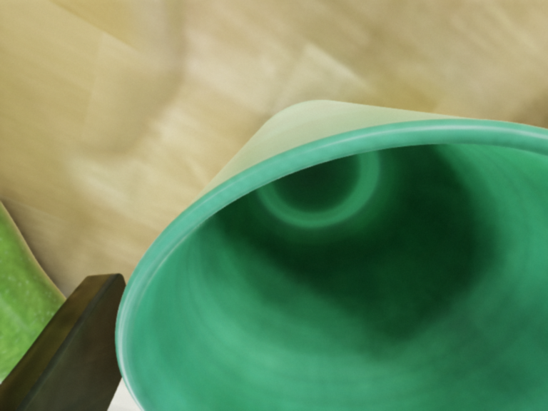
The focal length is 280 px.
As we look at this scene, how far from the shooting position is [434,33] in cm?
9.1

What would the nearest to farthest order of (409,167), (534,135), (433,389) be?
(534,135) < (433,389) < (409,167)

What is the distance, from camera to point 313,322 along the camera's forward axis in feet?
0.287

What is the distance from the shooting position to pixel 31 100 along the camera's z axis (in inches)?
4.04

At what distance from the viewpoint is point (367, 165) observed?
0.361 feet

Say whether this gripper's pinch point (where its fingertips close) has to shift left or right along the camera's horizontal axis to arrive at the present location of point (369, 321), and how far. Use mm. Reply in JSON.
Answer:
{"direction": "right", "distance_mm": 19}

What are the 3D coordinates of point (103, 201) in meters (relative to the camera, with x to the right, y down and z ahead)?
(-0.073, -0.002, 0.122)

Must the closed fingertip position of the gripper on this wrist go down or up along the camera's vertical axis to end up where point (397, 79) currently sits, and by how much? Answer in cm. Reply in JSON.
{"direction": "up", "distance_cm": 6.1}

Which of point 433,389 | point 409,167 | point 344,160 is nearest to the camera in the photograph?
point 433,389

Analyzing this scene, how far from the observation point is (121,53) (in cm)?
9.5

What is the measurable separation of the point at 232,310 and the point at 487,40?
0.116 m

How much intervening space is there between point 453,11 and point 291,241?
0.308ft

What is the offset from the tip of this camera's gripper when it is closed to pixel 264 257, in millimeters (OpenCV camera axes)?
(-13, 1, 21)

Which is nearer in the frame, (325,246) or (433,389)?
(433,389)

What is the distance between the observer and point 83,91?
10.1 centimetres

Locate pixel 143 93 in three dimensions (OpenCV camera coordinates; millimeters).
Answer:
(-47, -40, 101)

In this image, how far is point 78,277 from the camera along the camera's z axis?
5.62 inches

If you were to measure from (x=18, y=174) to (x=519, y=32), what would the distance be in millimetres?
190

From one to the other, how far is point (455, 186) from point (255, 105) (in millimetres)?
69

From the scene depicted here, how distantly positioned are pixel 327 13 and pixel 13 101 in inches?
4.51

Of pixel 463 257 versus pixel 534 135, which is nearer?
pixel 534 135

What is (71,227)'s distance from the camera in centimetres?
12.8

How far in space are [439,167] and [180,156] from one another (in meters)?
0.089

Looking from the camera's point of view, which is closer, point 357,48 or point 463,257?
point 463,257

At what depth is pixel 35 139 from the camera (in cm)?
10.9

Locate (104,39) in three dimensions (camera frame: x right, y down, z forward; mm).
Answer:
(-56, -55, 93)

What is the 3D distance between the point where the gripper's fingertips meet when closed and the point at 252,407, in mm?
35
